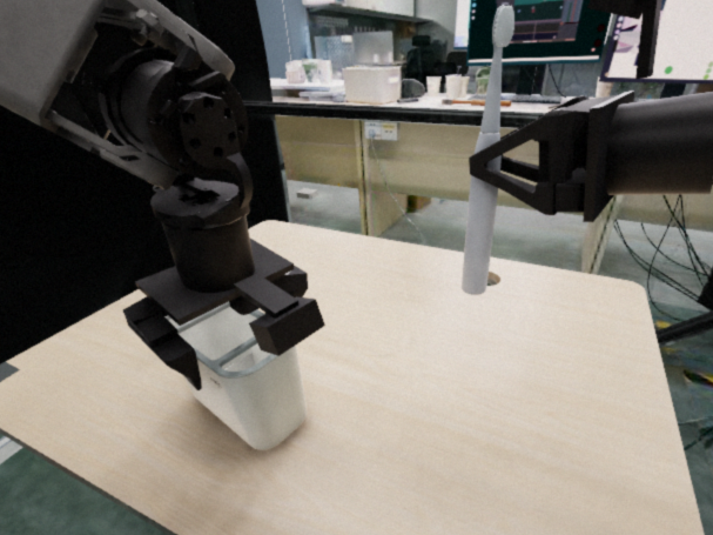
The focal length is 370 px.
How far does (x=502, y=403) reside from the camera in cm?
39.9

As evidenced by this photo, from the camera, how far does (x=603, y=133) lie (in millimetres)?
209

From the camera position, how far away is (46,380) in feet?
1.633

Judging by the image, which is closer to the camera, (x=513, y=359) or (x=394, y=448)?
(x=394, y=448)

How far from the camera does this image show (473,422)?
1.251 ft

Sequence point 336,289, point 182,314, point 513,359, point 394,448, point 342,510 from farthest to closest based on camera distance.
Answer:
point 336,289
point 513,359
point 394,448
point 342,510
point 182,314

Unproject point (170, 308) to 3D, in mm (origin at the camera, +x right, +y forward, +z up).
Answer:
(-132, 279, -31)

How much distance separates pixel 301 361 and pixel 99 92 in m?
0.346

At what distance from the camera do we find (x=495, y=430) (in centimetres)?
37.0

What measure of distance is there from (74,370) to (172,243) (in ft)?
1.184

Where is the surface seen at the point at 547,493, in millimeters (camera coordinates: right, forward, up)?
(174, 309, -205)

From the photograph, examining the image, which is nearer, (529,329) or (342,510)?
(342,510)

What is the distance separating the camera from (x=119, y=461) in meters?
0.383

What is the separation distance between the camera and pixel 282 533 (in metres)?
0.306

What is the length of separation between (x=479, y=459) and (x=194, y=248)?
0.317 metres

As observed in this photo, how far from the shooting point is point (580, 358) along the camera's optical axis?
0.450 metres

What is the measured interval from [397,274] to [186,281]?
0.425m
